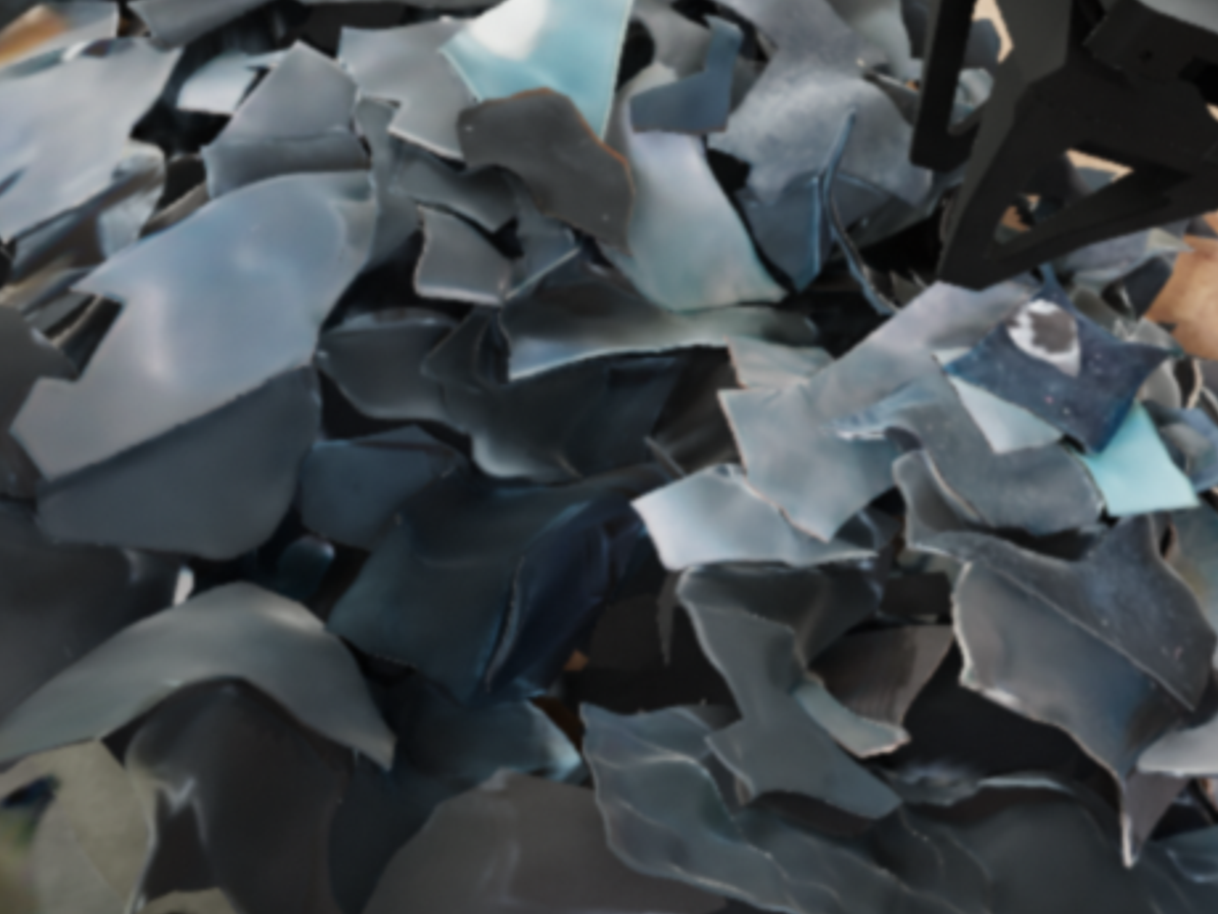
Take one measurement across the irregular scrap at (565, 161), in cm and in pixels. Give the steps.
True span ≈ 6.8 cm
Opposite edges: (474, 106), (634, 203)
Span in the image = √((634 − 474)² + (203 − 106)²) = 187 px
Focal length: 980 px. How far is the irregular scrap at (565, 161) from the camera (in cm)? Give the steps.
Distance = focal length × true span / span in the image = 980 × 6.8 / 187 = 35.6 cm
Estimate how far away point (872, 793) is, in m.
0.250
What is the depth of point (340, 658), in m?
0.285
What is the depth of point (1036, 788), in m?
0.270
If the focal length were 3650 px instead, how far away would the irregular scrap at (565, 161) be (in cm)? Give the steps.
Distance = focal length × true span / span in the image = 3650 × 6.8 / 187 = 132.7 cm
